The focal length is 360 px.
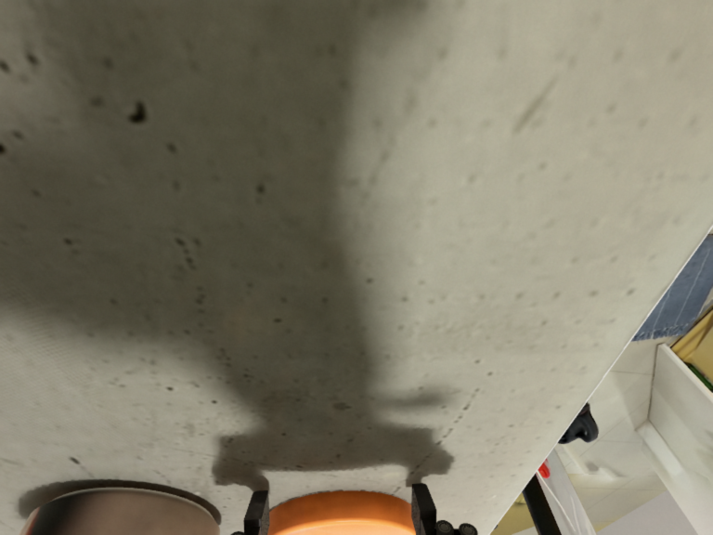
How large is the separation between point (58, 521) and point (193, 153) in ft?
0.59

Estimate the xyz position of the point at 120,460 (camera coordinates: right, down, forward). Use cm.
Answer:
(-10.3, 8.4, 15.6)

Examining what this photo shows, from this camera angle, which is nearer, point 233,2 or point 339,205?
point 233,2

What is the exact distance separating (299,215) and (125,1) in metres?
0.05

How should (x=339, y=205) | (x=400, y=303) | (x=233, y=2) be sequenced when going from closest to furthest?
(x=233, y=2)
(x=339, y=205)
(x=400, y=303)

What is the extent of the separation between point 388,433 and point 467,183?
11.5cm

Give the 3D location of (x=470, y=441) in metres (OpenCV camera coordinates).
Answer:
(0.052, 0.080, 0.164)

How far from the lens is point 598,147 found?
0.08 metres

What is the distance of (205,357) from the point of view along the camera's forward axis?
11.9 centimetres

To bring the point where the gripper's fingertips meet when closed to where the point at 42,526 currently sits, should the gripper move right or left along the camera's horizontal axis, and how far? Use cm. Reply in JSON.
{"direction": "left", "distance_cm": 12.8}

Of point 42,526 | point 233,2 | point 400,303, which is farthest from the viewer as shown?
point 42,526

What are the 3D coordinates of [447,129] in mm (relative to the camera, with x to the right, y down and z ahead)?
(20, -30, 78)

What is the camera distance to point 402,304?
10.9cm

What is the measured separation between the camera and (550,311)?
11.5 centimetres

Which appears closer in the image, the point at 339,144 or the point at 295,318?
the point at 339,144

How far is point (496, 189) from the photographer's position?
88 millimetres

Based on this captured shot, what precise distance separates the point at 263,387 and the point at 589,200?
0.12 meters

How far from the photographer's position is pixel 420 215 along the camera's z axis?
91 mm

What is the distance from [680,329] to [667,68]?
1.90m

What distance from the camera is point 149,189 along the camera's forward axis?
83 mm

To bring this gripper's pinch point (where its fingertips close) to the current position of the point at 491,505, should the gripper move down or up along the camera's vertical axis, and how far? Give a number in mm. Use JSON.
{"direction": "down", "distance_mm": 25}

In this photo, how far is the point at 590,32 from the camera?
0.07m

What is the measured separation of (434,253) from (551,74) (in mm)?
47

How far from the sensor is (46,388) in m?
0.12

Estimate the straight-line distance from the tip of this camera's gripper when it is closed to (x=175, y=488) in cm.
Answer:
8.2

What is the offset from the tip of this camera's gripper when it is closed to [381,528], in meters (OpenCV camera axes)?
(0.020, 0.017, 0.008)

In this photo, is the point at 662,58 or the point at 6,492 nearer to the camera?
the point at 662,58
